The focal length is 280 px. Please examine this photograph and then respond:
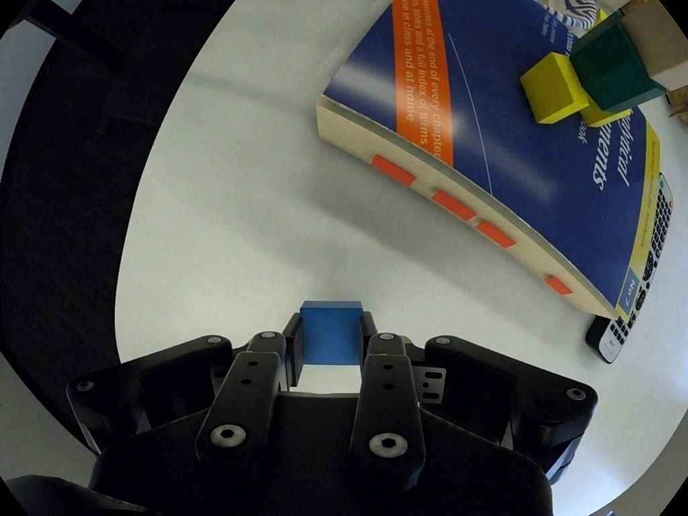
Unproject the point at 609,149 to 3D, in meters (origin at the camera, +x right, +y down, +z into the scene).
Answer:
(0.172, -0.070, 0.114)

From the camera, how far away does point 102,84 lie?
82.4 cm

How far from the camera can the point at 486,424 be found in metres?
0.065

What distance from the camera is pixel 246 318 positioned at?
172mm

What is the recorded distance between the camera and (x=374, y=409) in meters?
0.045

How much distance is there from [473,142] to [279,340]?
0.114m

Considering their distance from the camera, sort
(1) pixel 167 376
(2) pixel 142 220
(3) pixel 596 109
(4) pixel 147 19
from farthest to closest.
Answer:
(4) pixel 147 19, (2) pixel 142 220, (3) pixel 596 109, (1) pixel 167 376

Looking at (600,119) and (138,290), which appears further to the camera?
(138,290)

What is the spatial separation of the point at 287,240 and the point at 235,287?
46 mm

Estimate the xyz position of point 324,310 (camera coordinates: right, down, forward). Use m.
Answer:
(-0.009, 0.024, 0.125)

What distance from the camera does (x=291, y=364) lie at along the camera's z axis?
0.329ft

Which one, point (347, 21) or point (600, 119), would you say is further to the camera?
point (347, 21)

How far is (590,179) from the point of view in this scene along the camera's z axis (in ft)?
0.372

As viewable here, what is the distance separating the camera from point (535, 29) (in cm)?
10.7

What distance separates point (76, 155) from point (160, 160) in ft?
4.739

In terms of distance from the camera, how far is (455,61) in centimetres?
10.7

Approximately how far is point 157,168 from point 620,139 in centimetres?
32.7

